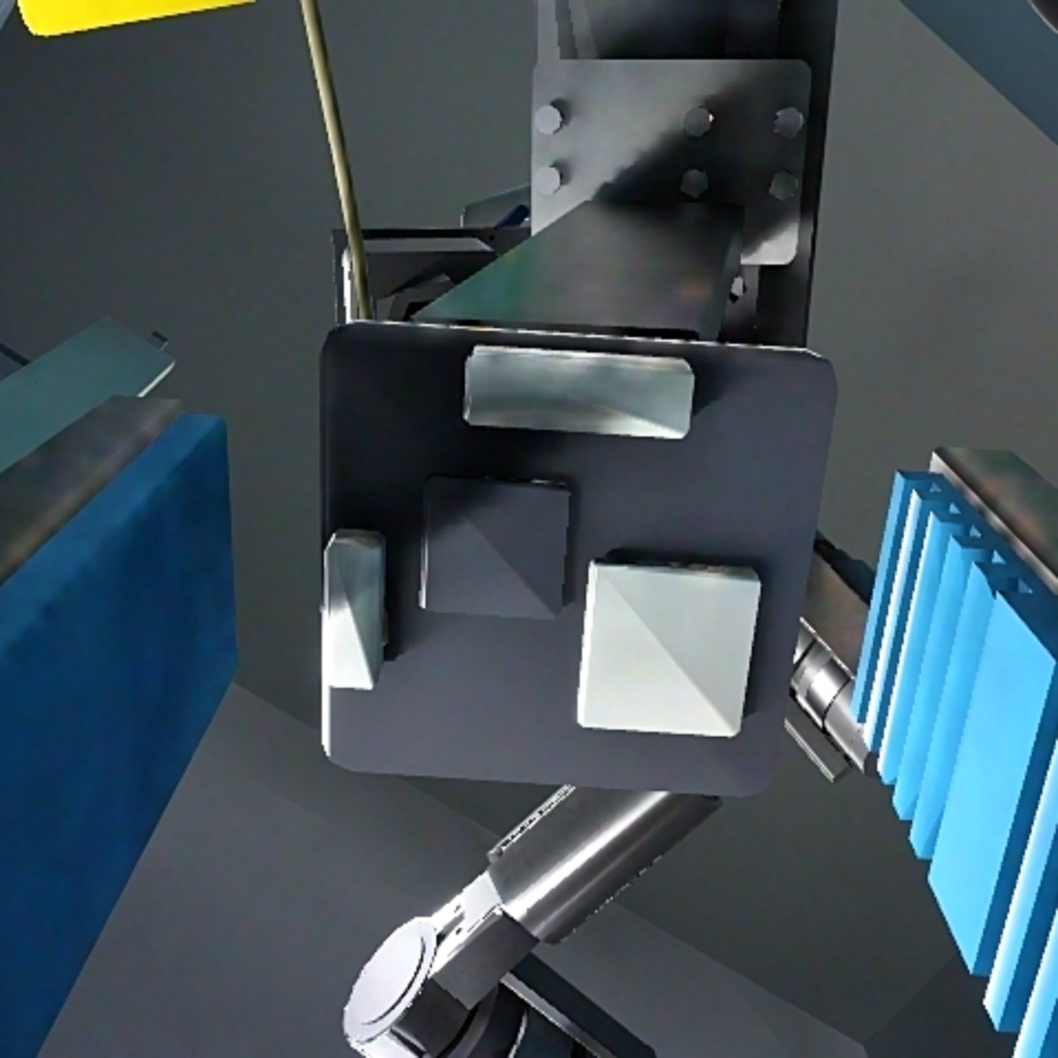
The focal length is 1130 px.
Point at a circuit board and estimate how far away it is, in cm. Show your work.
Location: (499, 521)
Opposite edges: (319, 404), (837, 390)
Apparent size = √((837 − 319)² + (404 − 390)²) = 518 px
Physical size ≈ 3.8 cm
Distance = focal length × physical size ÷ apparent size = 1130 × 3.8 ÷ 518 = 8.3 cm
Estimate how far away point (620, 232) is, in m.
0.131
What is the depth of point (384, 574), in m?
0.089
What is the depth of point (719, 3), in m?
0.161
